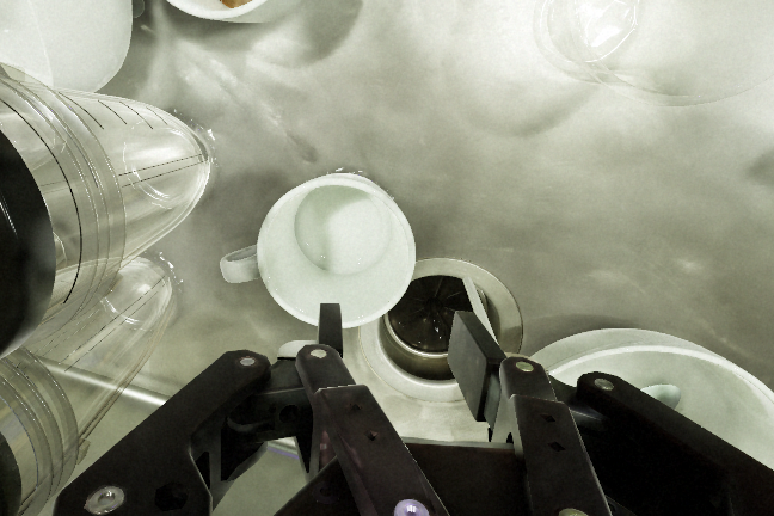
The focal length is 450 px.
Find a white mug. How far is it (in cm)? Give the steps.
Pixel: (374, 240)
Edges: (274, 204), (386, 311)
Apparent size = √((386 − 274)² + (311 − 204)²) = 155 px
Actual size ≈ 8.8 cm
Distance = focal length × actual size / apparent size = 450 × 8.8 / 155 = 25.5 cm
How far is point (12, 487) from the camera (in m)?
0.171
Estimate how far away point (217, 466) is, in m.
0.100
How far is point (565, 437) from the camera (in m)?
0.088
